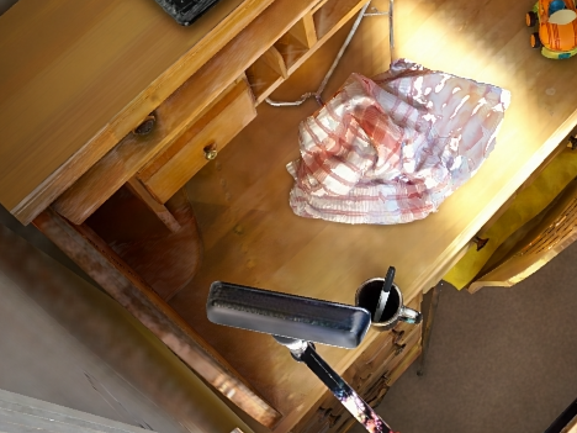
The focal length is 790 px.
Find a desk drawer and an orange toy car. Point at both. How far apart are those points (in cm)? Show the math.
Desk drawer: at (178, 154), depth ≈ 112.7 cm
Orange toy car: at (562, 36), depth ≈ 137.6 cm
Offset in the image plane ≈ 64.4 cm
Depth offset = 137.6 - 112.7 = 24.9 cm
Distance = sqrt(offset in the image plane^2 + depth offset^2) = sqrt(64.4^2 + 24.9^2) = 69.0 cm
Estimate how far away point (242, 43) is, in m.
1.021
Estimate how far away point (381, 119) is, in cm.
124.3
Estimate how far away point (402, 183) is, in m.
1.333
